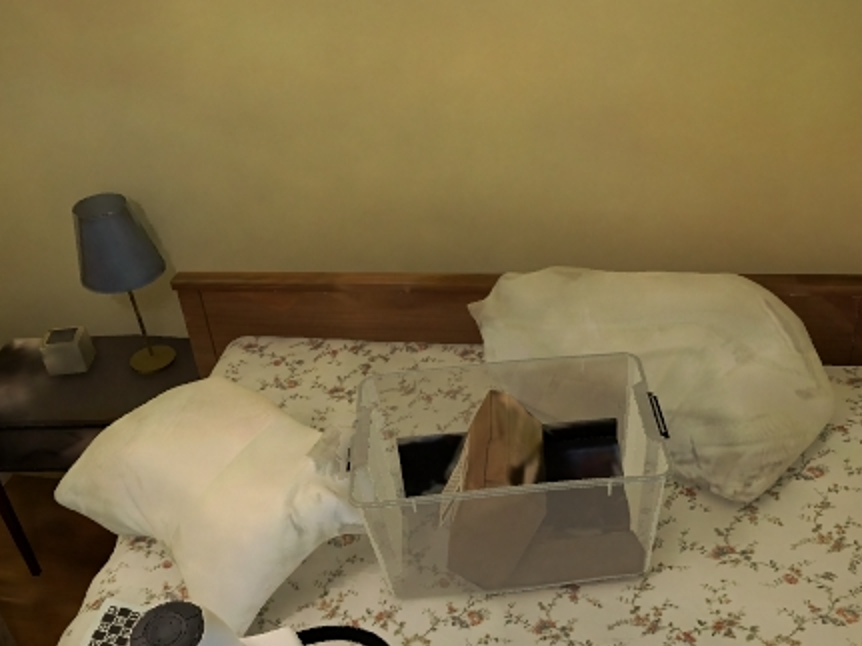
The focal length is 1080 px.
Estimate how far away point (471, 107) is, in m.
2.431
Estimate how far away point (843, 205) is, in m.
2.364
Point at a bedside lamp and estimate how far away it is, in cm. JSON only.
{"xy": [99, 237], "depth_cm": 265.9}
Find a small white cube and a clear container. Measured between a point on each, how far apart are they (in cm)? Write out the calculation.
Small white cube: at (67, 349), depth ≈ 291.6 cm
Clear container: at (427, 553), depth ≈ 184.1 cm
Difference across the image ≈ 111.9 cm
Depth difference = 291.6 − 184.1 = 107.5 cm
Distance = √(difference across the image² + depth difference²) = √(111.9² + 107.5²) = 155.2 cm
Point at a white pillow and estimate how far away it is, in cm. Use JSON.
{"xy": [211, 453], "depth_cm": 199.7}
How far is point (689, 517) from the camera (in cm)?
207.2
